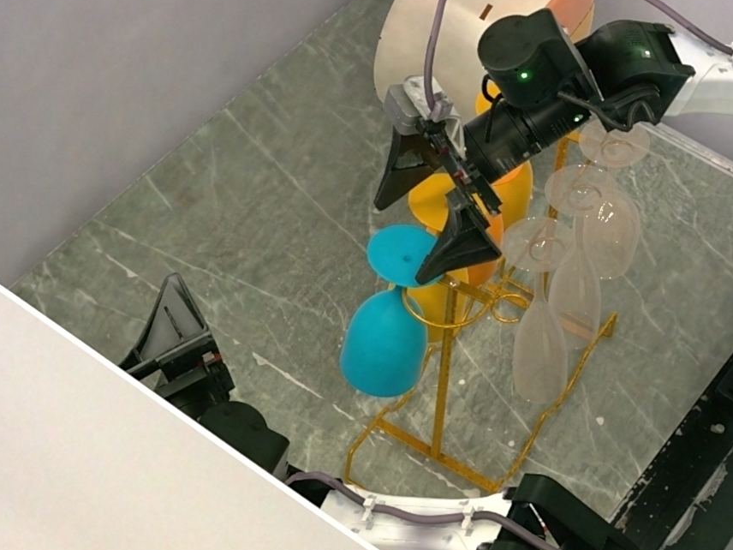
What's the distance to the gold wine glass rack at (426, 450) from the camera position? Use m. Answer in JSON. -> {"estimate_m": 1.66}
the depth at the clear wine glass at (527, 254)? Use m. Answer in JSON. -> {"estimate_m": 1.45}
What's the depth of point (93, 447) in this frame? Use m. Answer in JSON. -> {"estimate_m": 0.76}
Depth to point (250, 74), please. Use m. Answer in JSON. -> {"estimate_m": 2.05}
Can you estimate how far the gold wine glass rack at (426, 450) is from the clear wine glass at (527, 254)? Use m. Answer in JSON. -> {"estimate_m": 0.30}
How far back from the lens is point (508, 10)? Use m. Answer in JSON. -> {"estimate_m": 1.80}
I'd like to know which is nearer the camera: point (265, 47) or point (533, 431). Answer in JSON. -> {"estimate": "point (533, 431)"}
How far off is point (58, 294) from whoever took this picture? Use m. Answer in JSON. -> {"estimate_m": 1.82}
